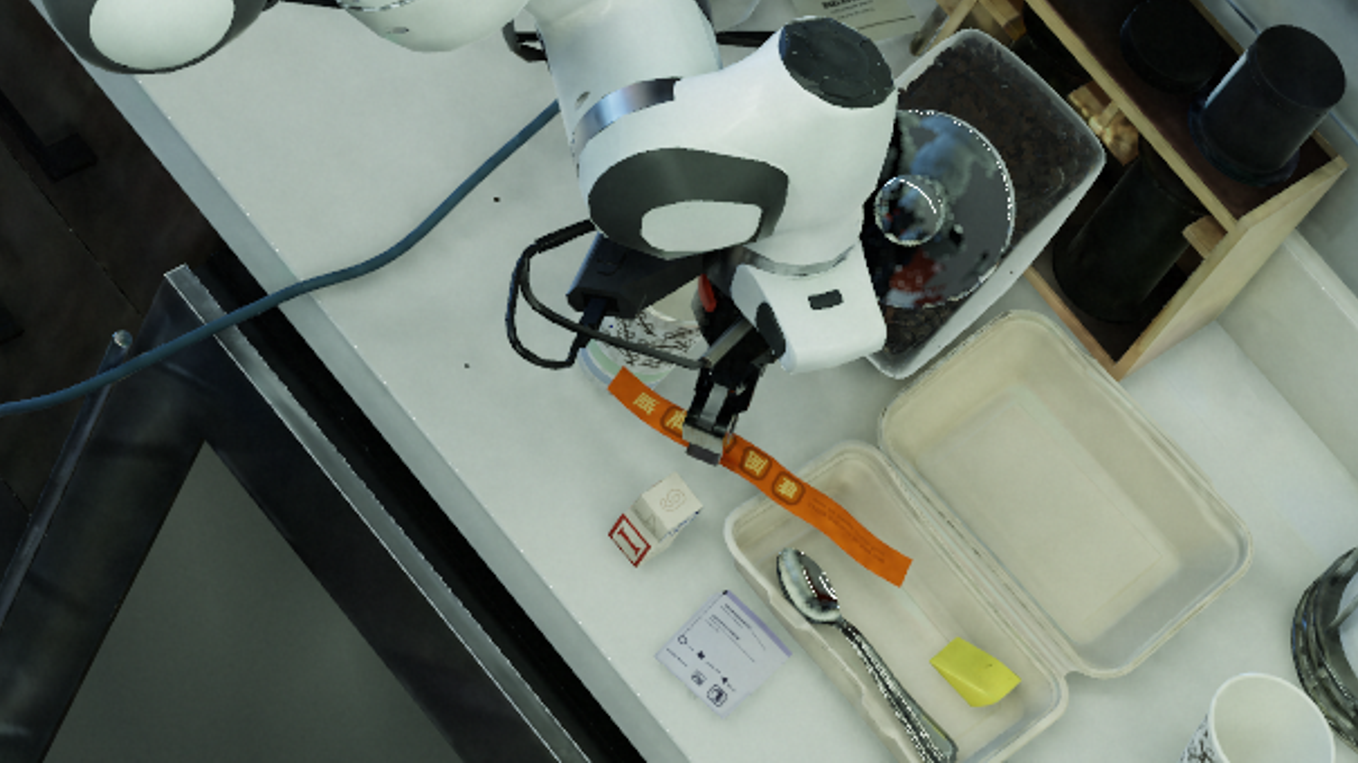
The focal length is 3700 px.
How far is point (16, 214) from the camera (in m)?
2.618
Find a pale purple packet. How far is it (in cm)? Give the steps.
Pixel: (726, 645)
Endpoints: (688, 619), (758, 686)
Span in the image = √((758 - 688)² + (686 - 619)²) = 97 px
Real span ≈ 6.2 cm
Distance = focal length × real span / span in the image = 3700 × 6.2 / 97 = 236.5 cm
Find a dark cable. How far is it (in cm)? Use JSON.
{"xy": [292, 292], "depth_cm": 236.6}
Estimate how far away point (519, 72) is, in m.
2.545
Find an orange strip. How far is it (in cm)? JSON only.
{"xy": [793, 499], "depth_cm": 231.6}
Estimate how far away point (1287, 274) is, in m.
2.611
